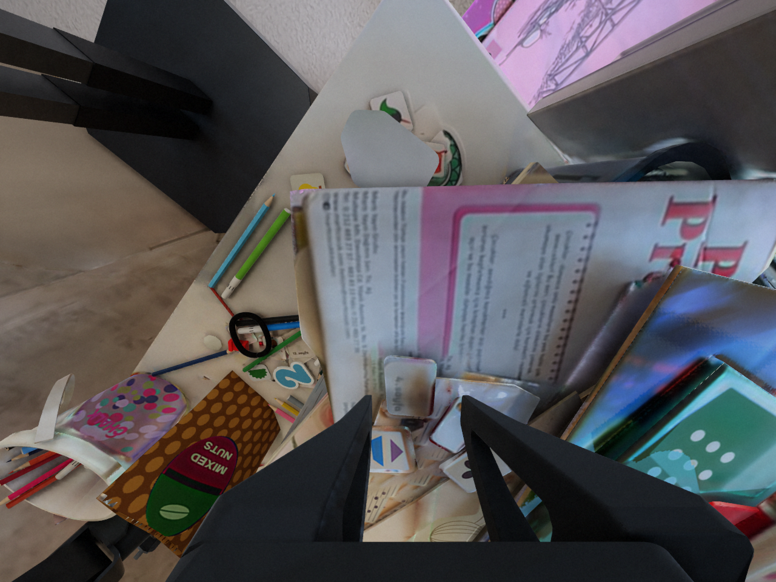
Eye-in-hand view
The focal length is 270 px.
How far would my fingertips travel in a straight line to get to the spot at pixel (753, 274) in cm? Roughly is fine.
It's 16 centimeters.
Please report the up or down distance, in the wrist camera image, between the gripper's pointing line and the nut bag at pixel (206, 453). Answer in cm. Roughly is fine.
21 centimeters down in the wrist view.
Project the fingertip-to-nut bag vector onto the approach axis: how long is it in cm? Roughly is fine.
20 centimeters more.
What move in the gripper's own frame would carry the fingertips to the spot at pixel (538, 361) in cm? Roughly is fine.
6 centimeters right, 1 centimeter up and 2 centimeters forward to reach the spot at pixel (538, 361).
